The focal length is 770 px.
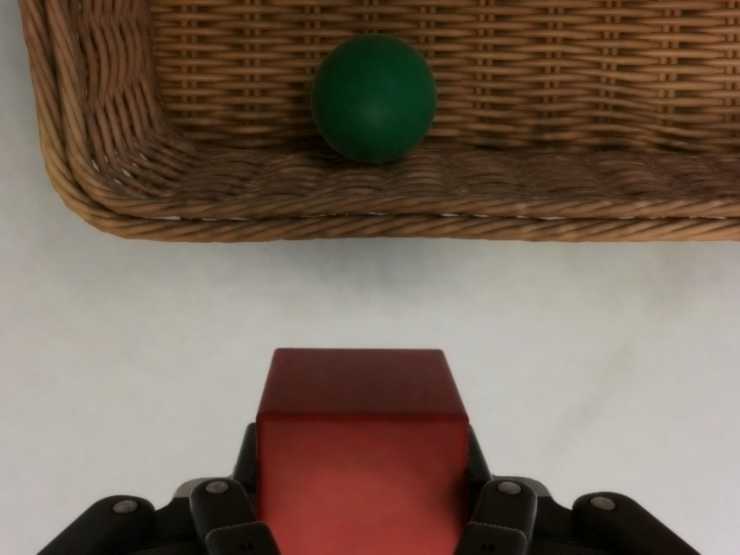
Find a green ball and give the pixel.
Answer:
(388,78)

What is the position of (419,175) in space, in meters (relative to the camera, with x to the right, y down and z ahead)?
(0.017, -0.036, 0.270)

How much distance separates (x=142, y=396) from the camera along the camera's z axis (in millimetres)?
326

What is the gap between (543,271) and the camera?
0.32 metres

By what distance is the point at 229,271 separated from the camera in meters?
0.31

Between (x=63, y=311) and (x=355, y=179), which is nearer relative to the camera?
(x=355, y=179)

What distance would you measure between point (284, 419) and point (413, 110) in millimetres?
122

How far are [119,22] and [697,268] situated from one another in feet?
0.80

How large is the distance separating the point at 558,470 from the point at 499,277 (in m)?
0.09

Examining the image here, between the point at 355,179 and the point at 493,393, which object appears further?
the point at 493,393

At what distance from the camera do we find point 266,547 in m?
0.14

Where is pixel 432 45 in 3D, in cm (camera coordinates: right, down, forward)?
(2.3, -8.7, 28.8)

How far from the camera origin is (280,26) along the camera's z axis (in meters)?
0.29

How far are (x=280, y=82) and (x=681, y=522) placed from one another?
257 mm

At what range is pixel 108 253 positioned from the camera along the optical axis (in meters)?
0.31

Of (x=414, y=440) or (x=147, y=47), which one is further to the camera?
(x=147, y=47)

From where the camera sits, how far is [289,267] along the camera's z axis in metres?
0.31

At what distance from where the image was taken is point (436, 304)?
319 mm
